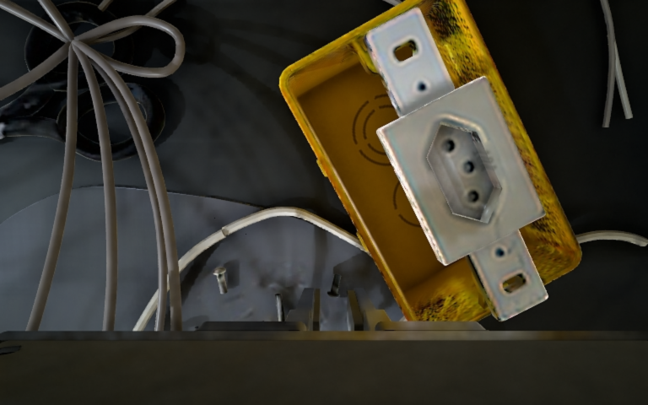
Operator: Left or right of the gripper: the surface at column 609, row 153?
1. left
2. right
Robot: 2
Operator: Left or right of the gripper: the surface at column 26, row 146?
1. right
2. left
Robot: 2
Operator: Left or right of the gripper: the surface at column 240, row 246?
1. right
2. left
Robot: 2
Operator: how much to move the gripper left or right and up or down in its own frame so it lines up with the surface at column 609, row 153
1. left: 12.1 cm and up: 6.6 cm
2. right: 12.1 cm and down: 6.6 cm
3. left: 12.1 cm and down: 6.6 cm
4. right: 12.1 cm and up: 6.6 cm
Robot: 4
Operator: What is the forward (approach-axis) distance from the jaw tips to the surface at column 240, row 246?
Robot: 0.9 cm
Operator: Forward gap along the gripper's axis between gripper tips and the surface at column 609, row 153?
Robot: 0.7 cm
